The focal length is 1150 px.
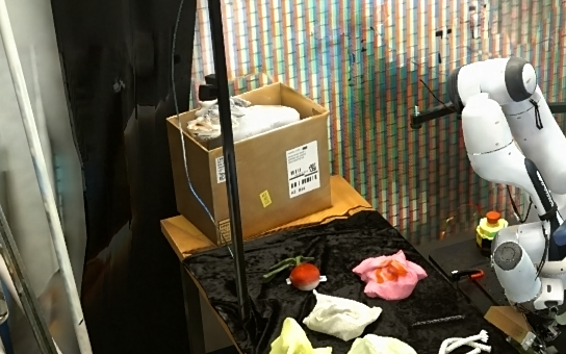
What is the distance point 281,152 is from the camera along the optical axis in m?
3.260

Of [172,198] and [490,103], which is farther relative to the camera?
[172,198]

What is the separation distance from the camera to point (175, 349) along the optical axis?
3.882 m

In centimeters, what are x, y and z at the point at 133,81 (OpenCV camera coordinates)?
(-43.9, -28.0, 340.0)

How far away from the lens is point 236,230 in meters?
2.788

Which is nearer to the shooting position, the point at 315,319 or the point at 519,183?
the point at 519,183

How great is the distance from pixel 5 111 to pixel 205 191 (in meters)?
0.650

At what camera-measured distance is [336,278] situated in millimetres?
3100

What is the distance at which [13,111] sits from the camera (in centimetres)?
338.4

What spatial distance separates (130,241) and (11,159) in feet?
1.430

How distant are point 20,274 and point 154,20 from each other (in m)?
0.816

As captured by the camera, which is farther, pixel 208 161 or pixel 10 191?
pixel 10 191

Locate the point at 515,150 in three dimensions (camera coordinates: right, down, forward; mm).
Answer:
(540, -61, 2657)

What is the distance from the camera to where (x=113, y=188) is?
3.487 meters

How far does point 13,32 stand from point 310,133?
0.888 meters

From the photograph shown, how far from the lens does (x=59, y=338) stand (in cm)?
378.3

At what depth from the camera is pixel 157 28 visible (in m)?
3.321

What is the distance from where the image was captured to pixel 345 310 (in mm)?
2865

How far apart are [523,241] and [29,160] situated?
5.067 ft

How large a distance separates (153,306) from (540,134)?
150.2 centimetres

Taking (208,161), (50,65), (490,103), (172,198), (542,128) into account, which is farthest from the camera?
(172,198)

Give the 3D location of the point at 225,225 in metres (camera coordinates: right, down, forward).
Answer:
(-0.162, 0.136, 3.255)

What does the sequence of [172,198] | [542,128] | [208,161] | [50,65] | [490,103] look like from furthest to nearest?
[172,198]
[50,65]
[208,161]
[542,128]
[490,103]
